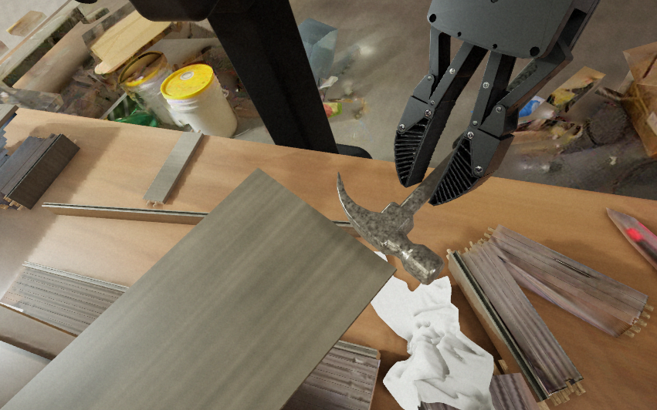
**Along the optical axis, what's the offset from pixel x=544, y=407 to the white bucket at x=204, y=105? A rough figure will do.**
~151 cm

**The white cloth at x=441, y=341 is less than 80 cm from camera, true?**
yes

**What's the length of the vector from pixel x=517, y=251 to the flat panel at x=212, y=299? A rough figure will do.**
~42 cm

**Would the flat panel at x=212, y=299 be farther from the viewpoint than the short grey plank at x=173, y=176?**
no

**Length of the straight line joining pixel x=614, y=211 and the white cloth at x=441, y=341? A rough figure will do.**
~35 cm

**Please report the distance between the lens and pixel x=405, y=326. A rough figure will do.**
~56 cm

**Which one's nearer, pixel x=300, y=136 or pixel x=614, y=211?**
pixel x=614, y=211

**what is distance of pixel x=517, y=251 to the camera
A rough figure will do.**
~52 cm

